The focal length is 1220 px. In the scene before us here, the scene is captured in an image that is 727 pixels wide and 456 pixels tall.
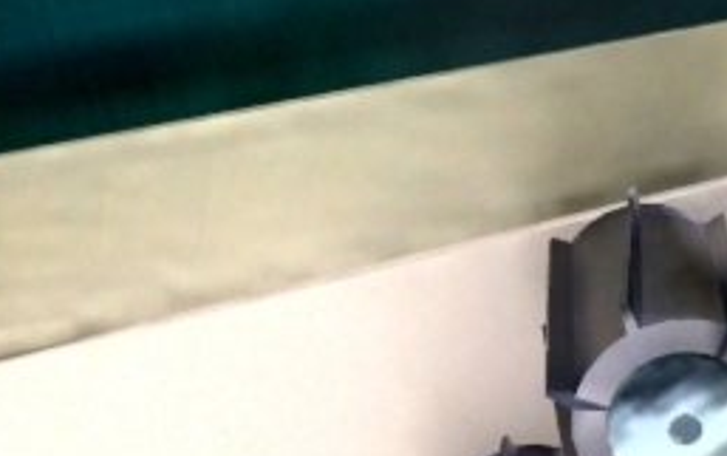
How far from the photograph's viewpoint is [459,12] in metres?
0.274

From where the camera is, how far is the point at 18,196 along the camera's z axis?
0.294m

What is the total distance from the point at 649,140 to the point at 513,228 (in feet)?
0.121

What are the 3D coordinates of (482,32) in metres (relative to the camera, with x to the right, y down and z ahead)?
(0.027, -0.044, 0.275)

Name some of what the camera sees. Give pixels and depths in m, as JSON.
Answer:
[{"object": "finned cylinder", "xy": [640, 372], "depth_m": 0.208}, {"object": "cardboard", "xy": [83, 244], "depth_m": 0.296}]

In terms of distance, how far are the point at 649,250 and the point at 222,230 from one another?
0.103 meters

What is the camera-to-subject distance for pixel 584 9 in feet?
0.889

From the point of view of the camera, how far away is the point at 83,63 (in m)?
0.288

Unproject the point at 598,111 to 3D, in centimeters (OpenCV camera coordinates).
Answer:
(5.3, -2.6, 27.2)

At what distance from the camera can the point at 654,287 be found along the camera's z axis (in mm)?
223

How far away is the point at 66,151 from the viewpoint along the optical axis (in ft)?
0.947

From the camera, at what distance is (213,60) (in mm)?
284

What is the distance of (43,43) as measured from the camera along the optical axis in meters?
0.287

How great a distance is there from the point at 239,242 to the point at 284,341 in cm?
2.6

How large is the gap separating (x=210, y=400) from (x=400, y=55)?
0.095 metres
